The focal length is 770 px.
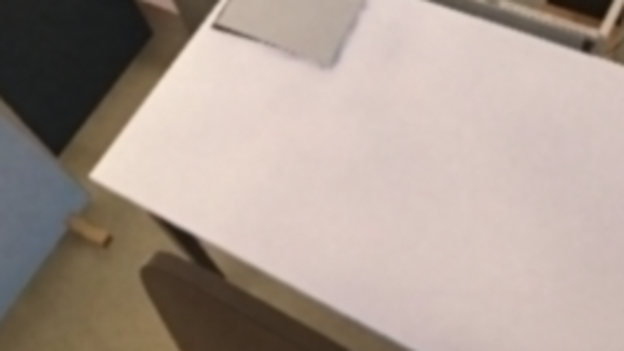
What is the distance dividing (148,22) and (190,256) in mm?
1098

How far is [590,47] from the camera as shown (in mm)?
2139

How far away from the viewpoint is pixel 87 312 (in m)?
2.265

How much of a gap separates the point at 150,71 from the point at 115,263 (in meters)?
0.698

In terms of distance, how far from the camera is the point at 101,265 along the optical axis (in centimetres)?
232.7

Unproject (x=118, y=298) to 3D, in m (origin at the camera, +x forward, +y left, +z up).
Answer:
(2.269, 0.573, -0.359)

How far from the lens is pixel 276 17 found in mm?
1724

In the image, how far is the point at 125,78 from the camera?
2640 mm

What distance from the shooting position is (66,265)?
234.7 centimetres

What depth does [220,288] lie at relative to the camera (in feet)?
3.351

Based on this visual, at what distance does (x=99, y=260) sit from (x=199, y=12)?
83.6cm

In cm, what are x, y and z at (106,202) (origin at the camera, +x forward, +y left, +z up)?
(242.5, 65.3, -8.4)

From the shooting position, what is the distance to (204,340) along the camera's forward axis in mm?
1223

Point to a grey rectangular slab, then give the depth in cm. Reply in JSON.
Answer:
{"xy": [279, 22], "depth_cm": 171.7}

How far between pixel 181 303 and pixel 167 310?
9.2cm
